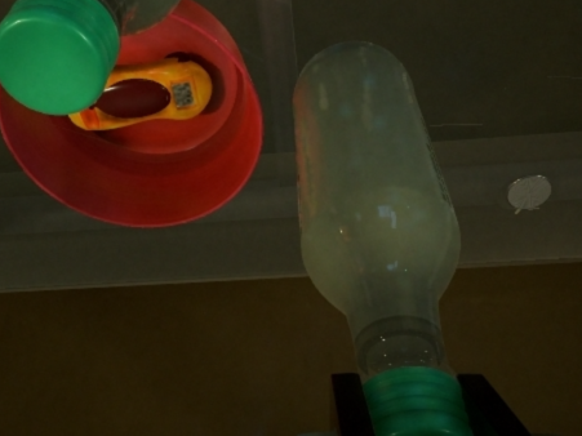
(1) Find the left/right offset of the bottle @ (383, 176) relative to the tips of the gripper.
Solution: Left by 0.2 cm
(2) How far above or below the gripper's pointing line is the bottle @ (383, 176) in the wrist camera image?
Solution: Up by 5.5 cm
(3) By how much should the gripper move forward to bring its tips level with the bottle @ (383, 176)?
Solution: About 3.3 cm
